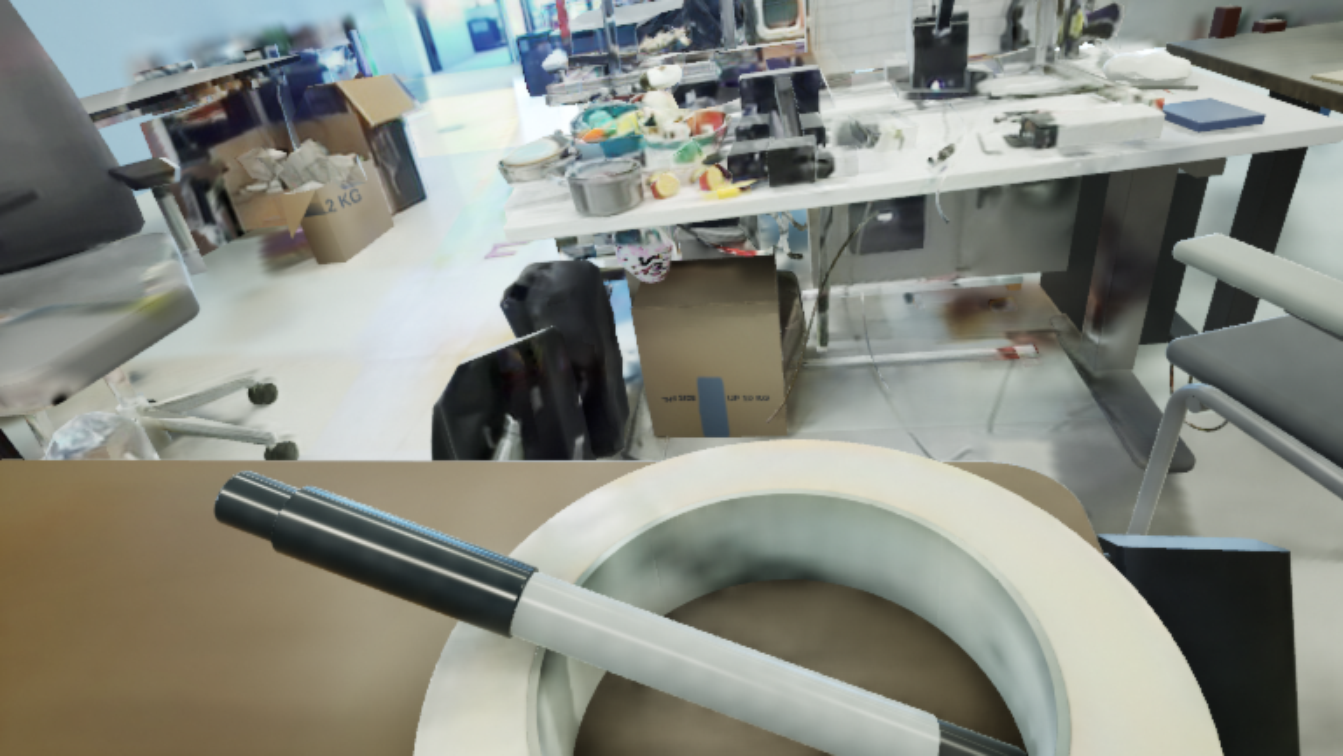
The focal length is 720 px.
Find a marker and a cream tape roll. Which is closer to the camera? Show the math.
Marker: at (572, 623), depth: about 11.2 cm
Cream tape roll: at (857, 517), depth: about 14.0 cm
Comparison: 11.2 < 14.0
Answer: marker
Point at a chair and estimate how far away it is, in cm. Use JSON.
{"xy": [1294, 366], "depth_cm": 76.1}
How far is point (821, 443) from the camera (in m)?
0.155
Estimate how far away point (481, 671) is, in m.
0.116
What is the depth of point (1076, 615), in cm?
10.9
